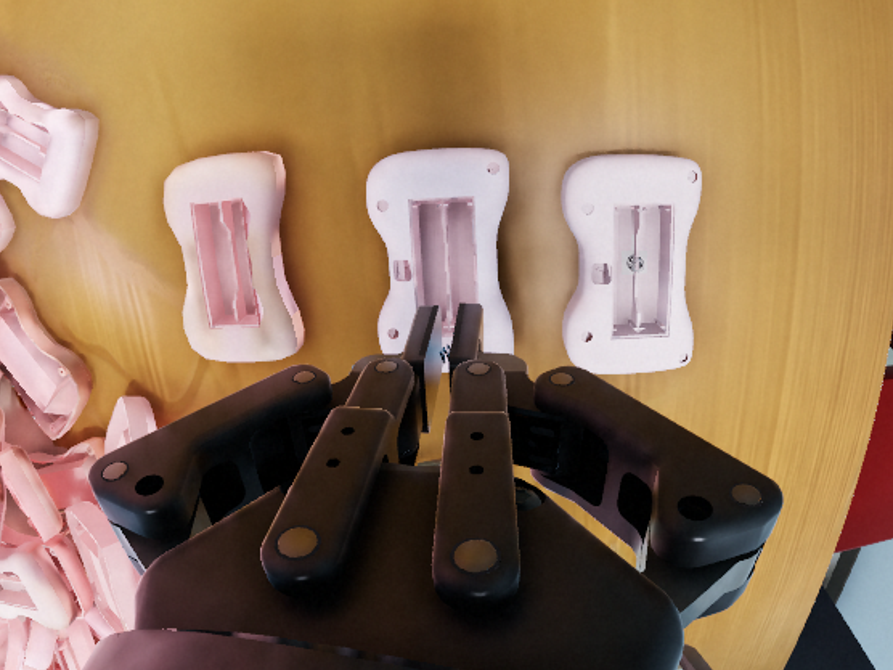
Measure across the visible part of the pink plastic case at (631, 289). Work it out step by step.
True size: about 8.3 cm
Opposite edges: (631, 154), (631, 372)
Size in the image = 372 - 154 = 218 px
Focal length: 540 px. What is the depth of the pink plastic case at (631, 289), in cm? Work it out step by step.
Distance = focal length * true size / size in the image = 540 * 8.3 / 218 = 20.6 cm
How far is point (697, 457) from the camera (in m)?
0.089
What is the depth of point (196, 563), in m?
0.068
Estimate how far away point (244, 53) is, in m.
0.186
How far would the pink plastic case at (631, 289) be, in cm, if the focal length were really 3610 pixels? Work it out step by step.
Distance = focal length * true size / size in the image = 3610 * 8.3 / 218 = 137.4 cm
